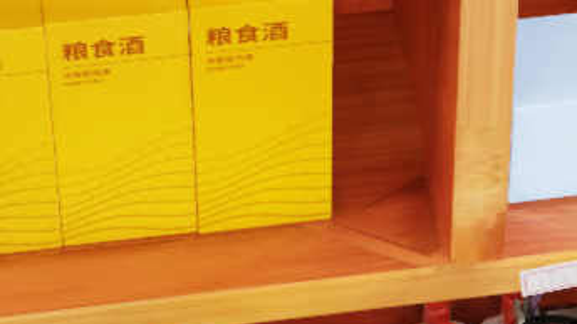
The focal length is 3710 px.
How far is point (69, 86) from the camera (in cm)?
252.0
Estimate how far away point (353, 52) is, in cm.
277.9
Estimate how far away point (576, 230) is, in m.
2.68
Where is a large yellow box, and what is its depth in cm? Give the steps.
Pixel: (121, 163)
Edge pixels: (52, 123), (192, 114)
Size in the image = sqrt((192 - 52)^2 + (123 - 114)^2) = 140 px
True size ≈ 9.7 cm
Depth = focal length * true size / size in the image = 3710 * 9.7 / 140 = 257.1 cm
